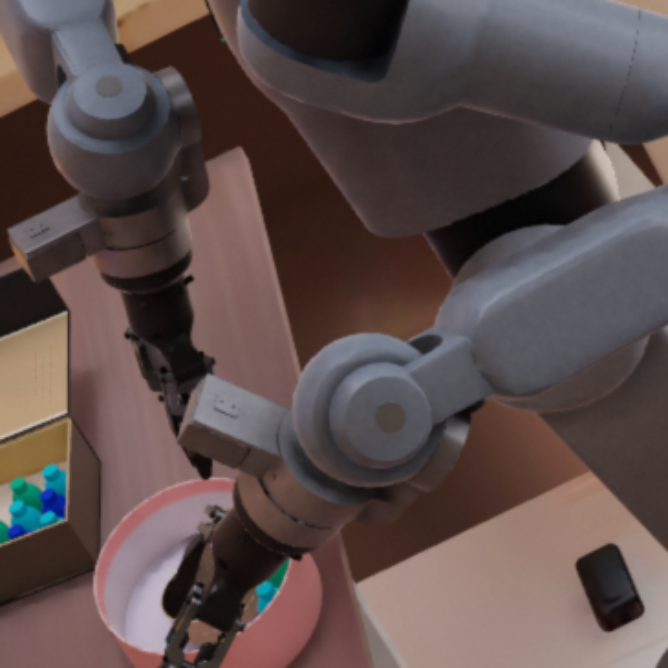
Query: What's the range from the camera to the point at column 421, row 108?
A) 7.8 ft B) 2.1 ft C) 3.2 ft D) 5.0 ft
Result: A) 7.8 ft
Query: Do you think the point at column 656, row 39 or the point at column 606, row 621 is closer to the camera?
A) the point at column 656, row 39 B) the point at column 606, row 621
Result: A) the point at column 656, row 39
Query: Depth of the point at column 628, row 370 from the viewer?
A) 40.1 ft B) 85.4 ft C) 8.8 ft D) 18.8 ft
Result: C) 8.8 ft
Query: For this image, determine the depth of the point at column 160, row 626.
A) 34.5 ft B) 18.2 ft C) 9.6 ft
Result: C) 9.6 ft
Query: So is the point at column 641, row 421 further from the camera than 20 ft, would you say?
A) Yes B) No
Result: B) No
